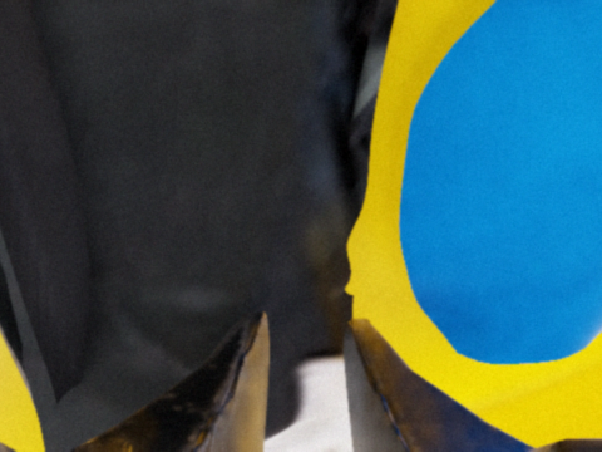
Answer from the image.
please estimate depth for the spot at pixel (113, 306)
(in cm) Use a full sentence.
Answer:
The depth of the spot at pixel (113, 306) is 15.3 cm.
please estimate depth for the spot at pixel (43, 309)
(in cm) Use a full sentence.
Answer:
The depth of the spot at pixel (43, 309) is 13.3 cm.
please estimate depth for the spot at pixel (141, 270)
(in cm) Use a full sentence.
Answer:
The depth of the spot at pixel (141, 270) is 15.5 cm.
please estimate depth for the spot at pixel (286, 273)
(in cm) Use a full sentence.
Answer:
The depth of the spot at pixel (286, 273) is 16.1 cm.
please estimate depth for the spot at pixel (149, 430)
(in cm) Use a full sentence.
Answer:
The depth of the spot at pixel (149, 430) is 8.1 cm.
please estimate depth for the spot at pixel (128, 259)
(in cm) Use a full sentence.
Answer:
The depth of the spot at pixel (128, 259) is 15.4 cm.
